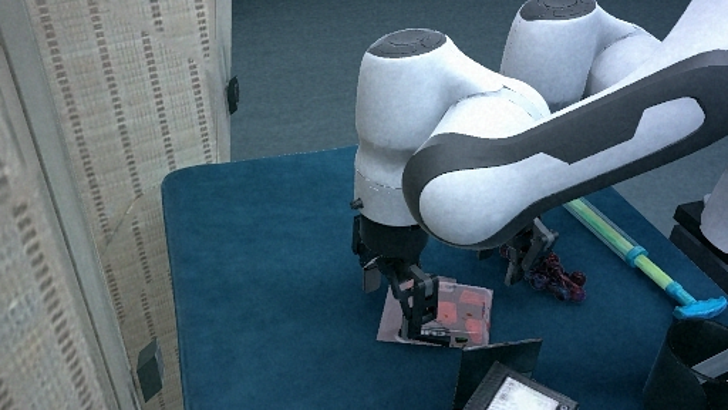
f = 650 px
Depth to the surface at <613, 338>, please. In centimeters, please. 79.6 centimetres
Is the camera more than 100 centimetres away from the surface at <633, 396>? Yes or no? no
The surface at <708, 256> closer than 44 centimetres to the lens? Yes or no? no
